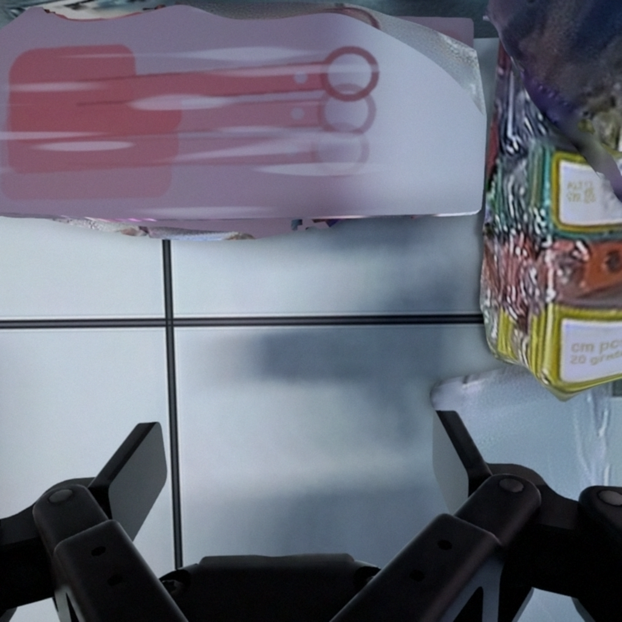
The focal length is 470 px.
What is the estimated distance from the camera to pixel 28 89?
278 millimetres

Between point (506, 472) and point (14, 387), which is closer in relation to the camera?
point (506, 472)

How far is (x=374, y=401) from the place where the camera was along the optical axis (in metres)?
0.310

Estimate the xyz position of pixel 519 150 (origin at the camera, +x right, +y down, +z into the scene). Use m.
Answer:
(0.106, -0.082, 0.241)

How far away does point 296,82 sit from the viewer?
271mm

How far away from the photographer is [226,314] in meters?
0.311

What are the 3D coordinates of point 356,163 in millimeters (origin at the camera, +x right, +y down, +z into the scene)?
(26, -84, 270)

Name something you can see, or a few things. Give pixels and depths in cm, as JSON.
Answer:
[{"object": "bagged spatulas", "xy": [208, 120], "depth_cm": 27.4}]

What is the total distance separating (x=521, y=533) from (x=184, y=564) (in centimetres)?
29.3

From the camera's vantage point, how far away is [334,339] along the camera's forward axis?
12.15 inches

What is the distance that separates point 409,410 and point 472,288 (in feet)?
0.291

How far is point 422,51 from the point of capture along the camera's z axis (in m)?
0.268

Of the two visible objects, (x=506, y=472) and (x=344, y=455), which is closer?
(x=506, y=472)

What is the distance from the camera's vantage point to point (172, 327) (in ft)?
1.029

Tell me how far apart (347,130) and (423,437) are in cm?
19.8

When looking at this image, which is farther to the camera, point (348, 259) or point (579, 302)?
point (348, 259)

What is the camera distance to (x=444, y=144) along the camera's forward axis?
0.878ft

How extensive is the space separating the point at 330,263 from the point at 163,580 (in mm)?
235
